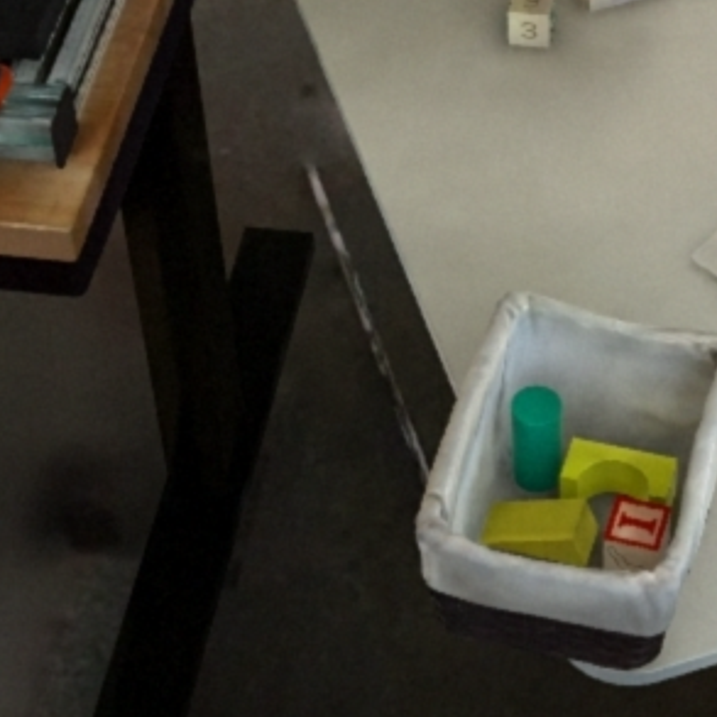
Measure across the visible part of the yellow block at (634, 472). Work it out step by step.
Physical span ≈ 6.3 cm
Opposite edges: (563, 468), (677, 476)
Span in pixels = √((677 - 563)² + (476 - 468)²) = 114 px
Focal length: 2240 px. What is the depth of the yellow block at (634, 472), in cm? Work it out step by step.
Distance from the camera = focal length × physical span / span in pixels = 2240 × 6.3 / 114 = 123.8 cm
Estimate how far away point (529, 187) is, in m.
1.466
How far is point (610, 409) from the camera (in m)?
1.296
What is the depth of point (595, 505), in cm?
126.2
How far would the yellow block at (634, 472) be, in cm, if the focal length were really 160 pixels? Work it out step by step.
Distance from the camera = focal length × physical span / span in pixels = 160 × 6.3 / 114 = 8.8 cm
